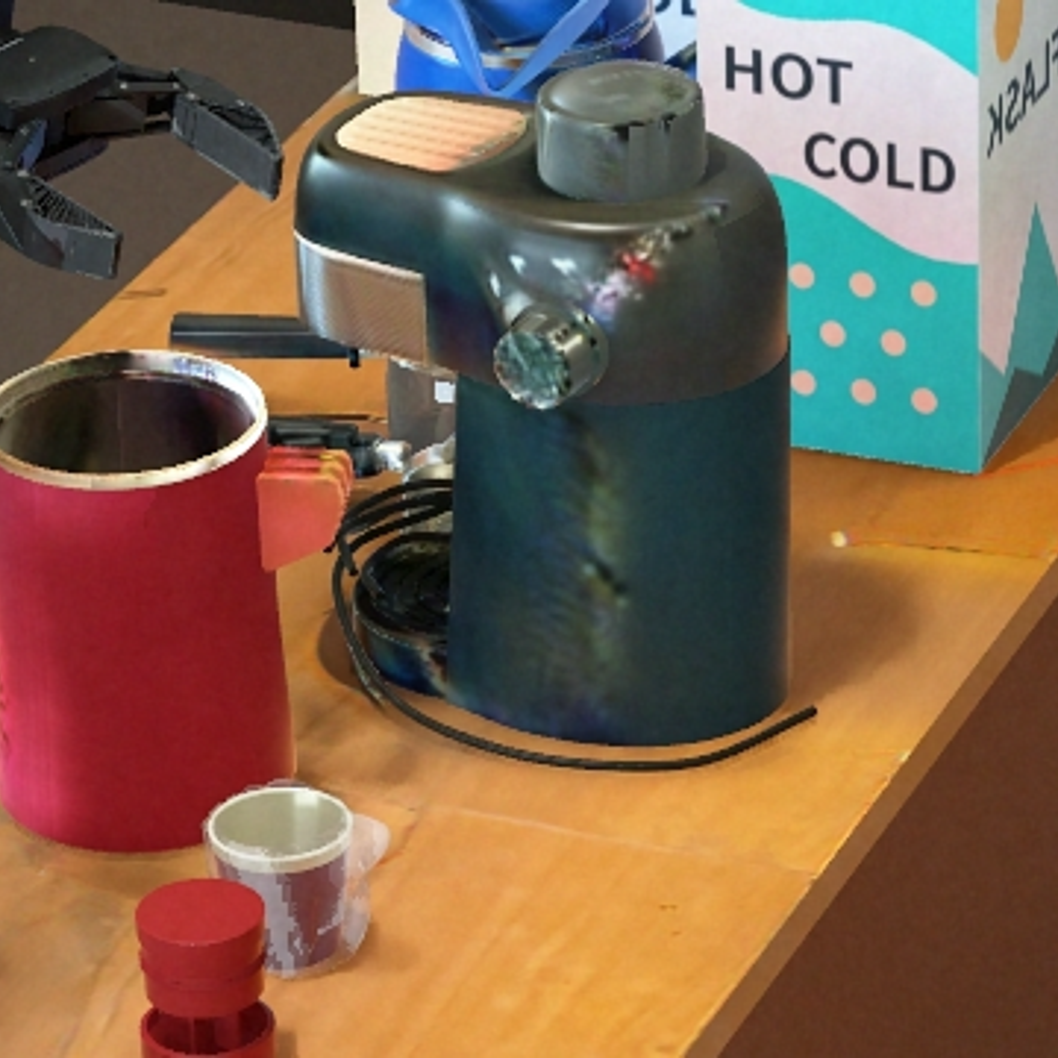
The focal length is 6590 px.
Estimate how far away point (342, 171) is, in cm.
305.1
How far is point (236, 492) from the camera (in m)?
2.963
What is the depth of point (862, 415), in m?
3.335
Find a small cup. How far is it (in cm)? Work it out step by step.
Pixel: (301, 827)
Edges: (260, 784), (355, 950)
Size in pixels = √((355 - 260)² + (950 - 784)²) = 191 px
Actual size ≈ 8.7 cm
Depth = focal length · actual size / size in pixels = 6590 · 8.7 / 191 = 300.2 cm
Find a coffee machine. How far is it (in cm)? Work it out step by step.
Pixel: (606, 498)
Edges: (542, 180), (542, 737)
Size in pixels = 737 - 180 = 557 px
Actual size ≈ 27.2 cm
Depth = focal length · actual size / size in pixels = 6590 · 27.2 / 557 = 321.8 cm
